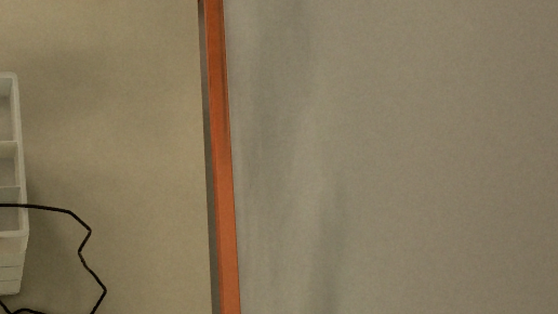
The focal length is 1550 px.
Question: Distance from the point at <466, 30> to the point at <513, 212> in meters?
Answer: 0.19

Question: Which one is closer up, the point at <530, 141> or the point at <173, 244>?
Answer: point at <530, 141>

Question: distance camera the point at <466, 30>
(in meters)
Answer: 1.30

